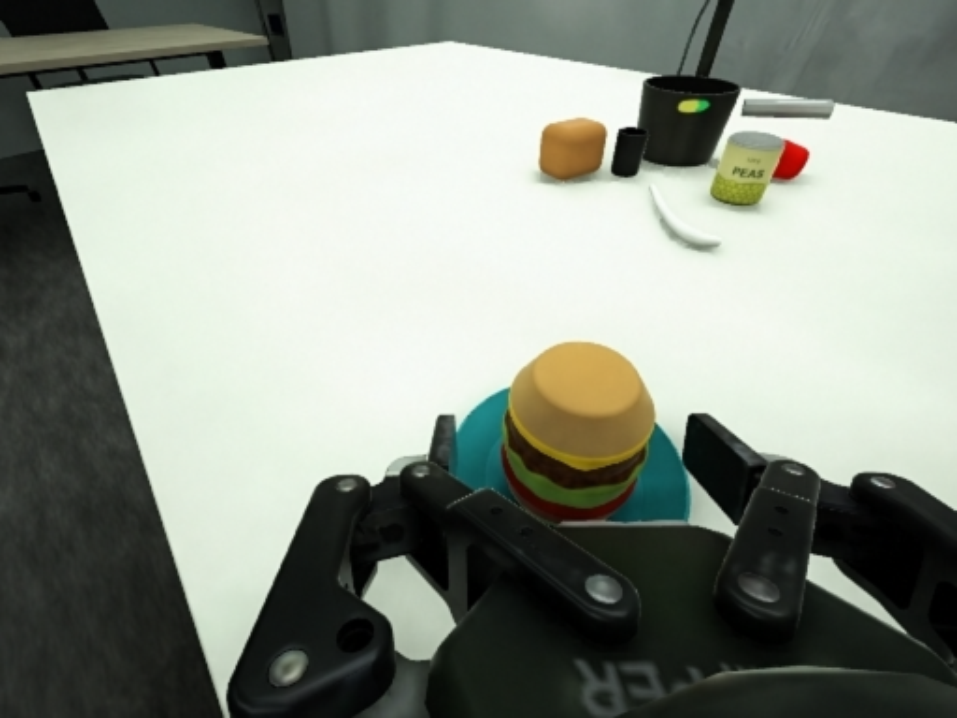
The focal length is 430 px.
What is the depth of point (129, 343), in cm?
25.1
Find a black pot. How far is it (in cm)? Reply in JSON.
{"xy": [685, 111], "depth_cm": 41.7}
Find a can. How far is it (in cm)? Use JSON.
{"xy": [750, 150], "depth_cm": 35.4}
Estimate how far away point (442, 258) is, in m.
0.320
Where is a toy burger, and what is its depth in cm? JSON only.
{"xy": [578, 472], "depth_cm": 13.5}
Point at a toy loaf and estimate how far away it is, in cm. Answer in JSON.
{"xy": [576, 156], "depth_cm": 40.9}
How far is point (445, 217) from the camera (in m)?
0.371
